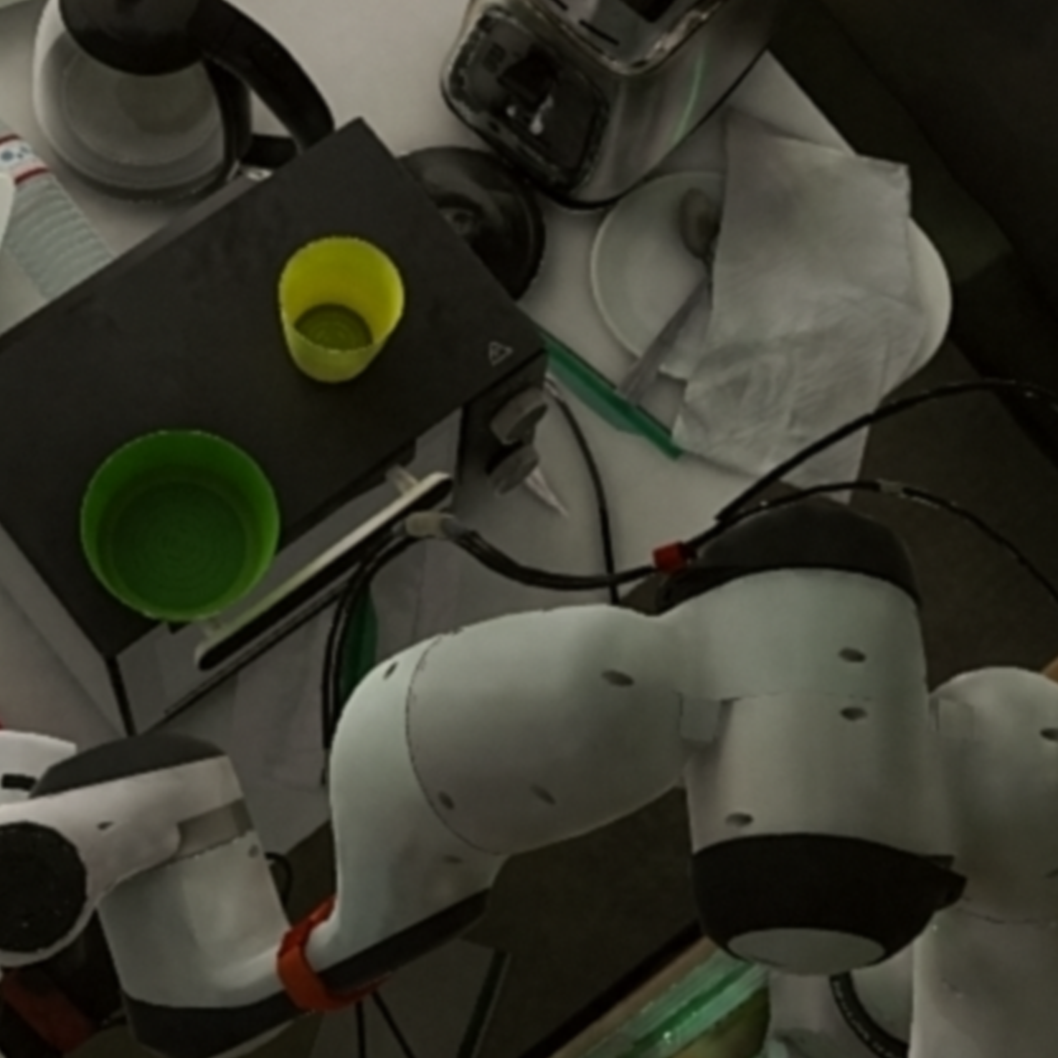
Q: What's the depth to the white sheet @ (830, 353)? No need to be exact.
A: approximately 1.7m
Q: The green bowl @ (153, 506) less wide than 0.2m? (Y/N)
A: Y
Q: Give me the range from the camera to the green bowl @ (153, 506). No need to be exact.
A: approximately 1.4m
